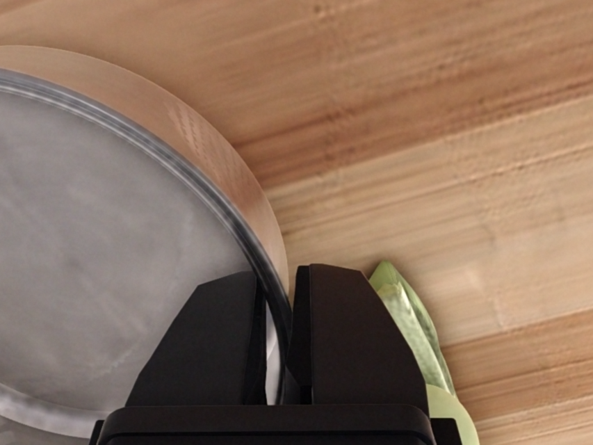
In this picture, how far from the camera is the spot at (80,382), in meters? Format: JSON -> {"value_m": 0.162}
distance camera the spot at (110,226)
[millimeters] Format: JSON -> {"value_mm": 141}
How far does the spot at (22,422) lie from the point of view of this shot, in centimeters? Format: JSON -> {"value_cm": 16.4}
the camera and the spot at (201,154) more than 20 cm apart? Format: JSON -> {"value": false}
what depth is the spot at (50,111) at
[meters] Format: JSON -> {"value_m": 0.130}
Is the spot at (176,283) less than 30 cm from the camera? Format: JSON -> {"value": true}
